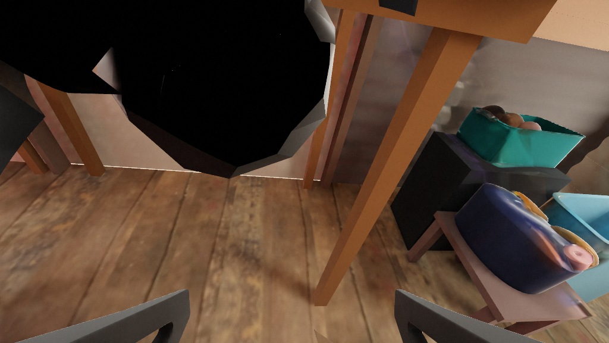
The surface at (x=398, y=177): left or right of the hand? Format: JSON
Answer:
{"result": "right"}
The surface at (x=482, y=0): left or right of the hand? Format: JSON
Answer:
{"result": "right"}
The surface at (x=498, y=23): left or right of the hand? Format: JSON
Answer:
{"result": "right"}
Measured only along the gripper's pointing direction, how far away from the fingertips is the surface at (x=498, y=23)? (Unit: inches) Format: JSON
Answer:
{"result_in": 6.6}
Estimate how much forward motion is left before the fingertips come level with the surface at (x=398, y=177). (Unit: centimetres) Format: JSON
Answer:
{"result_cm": 32.2}
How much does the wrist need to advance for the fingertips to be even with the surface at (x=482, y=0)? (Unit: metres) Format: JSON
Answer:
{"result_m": 0.155}
